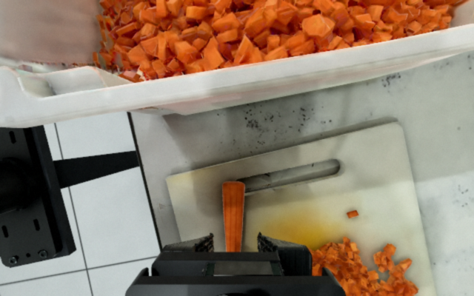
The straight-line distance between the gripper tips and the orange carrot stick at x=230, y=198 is five centimetres.
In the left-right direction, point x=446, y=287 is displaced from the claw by twenty-nine centimetres right.
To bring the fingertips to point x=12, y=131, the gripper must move twenty-seven centimetres left, eleven centimetres up and six centimetres forward.
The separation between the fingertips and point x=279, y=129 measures fifteen centimetres.
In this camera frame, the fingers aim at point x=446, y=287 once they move down.
